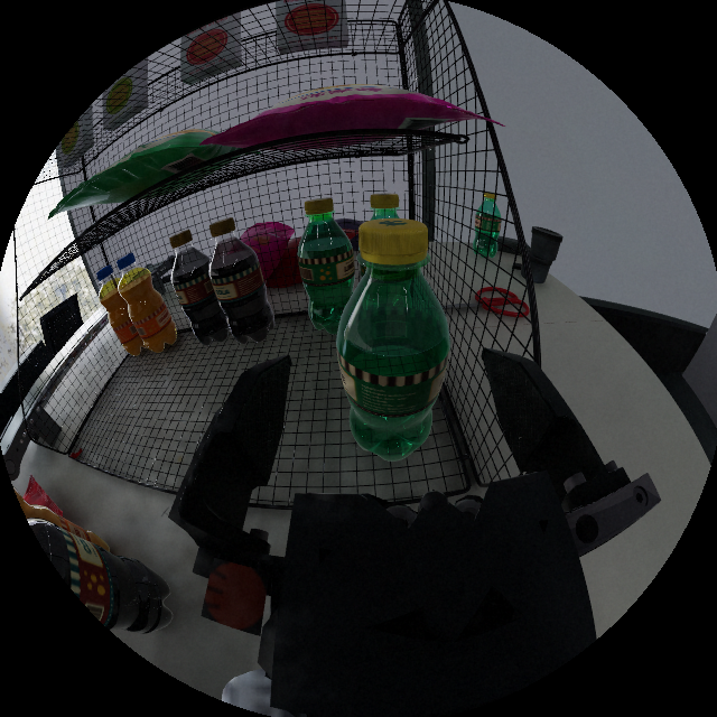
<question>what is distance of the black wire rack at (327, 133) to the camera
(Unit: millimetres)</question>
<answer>Approximately 89 millimetres.</answer>
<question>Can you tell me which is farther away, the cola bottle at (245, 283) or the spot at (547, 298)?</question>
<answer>The spot at (547, 298).</answer>
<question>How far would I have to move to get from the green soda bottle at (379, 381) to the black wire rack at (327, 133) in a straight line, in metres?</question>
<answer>Approximately 0.124 metres.</answer>
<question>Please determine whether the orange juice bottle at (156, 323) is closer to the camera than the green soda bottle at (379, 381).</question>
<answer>No.</answer>
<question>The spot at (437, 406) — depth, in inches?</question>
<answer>Approximately 8.6 inches.</answer>
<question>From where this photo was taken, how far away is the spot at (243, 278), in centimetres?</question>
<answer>Approximately 24.5 centimetres.</answer>
